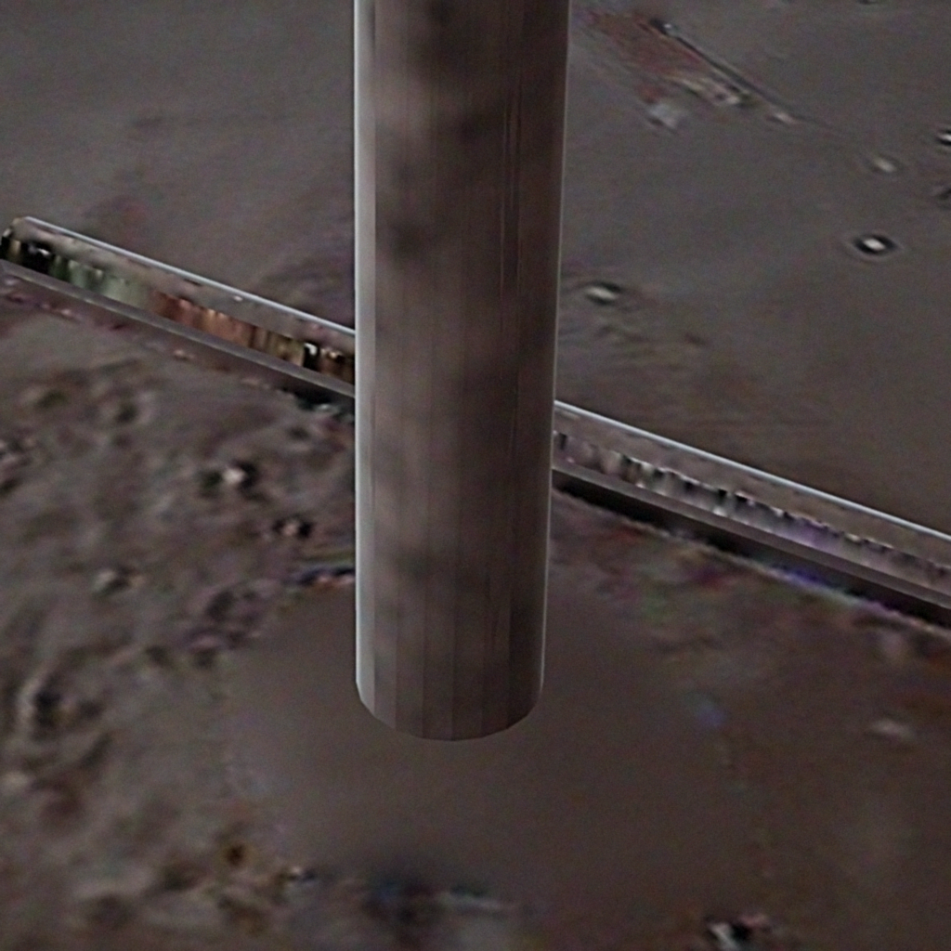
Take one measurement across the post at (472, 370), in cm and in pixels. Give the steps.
Actual span ≈ 5.4 cm
Endpoints: (355, 370), (556, 370)
Span in the image = 556 - 355 = 201 px
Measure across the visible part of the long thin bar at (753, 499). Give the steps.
Actual span ≈ 2.1 cm
Endpoints: (741, 535), (763, 472)
Span in the image = sqrt((763 - 741)^2 + (535 - 472)^2) = 67 px
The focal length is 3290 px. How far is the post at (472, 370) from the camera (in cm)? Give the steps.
Distance = focal length * actual span / span in the image = 3290 * 5.4 / 201 = 88.4 cm
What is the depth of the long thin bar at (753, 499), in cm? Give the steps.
Distance = focal length * actual span / span in the image = 3290 * 2.1 / 67 = 103.1 cm
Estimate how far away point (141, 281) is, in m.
1.114
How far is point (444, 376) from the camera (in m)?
0.871
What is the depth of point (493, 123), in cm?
82.6
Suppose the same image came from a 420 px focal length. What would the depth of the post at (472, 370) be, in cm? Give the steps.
Distance = focal length * actual span / span in the image = 420 * 5.4 / 201 = 11.3 cm
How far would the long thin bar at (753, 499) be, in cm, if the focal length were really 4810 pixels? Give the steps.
Distance = focal length * actual span / span in the image = 4810 * 2.1 / 67 = 150.8 cm
